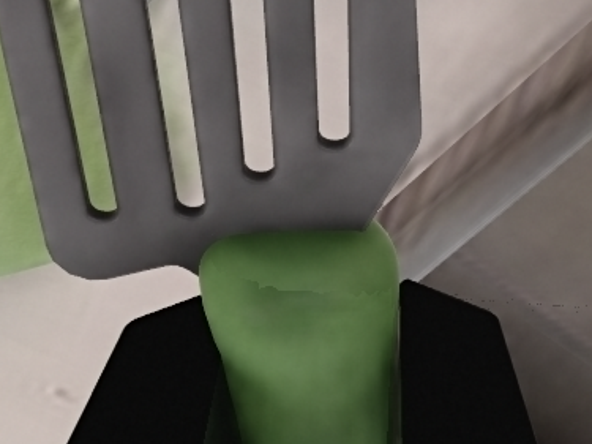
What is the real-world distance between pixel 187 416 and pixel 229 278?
0.039ft

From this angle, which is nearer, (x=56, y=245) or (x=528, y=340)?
(x=56, y=245)

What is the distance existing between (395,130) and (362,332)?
0.018 metres

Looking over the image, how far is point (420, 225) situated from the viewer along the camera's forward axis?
0.153 metres

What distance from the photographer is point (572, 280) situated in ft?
0.796

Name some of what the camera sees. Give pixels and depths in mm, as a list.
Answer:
- spatula (307, 250): 82 mm

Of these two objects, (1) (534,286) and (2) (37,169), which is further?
(1) (534,286)

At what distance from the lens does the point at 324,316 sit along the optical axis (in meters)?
0.080

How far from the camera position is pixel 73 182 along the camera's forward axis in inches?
3.26

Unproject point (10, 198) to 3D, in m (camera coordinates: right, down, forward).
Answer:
(-0.044, -0.004, 0.153)

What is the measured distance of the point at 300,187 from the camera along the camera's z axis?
0.082m

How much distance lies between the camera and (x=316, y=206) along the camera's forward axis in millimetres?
83

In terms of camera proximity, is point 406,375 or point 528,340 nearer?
point 406,375

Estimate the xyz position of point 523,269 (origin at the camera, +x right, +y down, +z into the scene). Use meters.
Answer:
(0.057, 0.012, 0.241)

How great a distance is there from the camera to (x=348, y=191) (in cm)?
8.2

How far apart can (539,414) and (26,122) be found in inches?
8.83

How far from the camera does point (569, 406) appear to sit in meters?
0.272
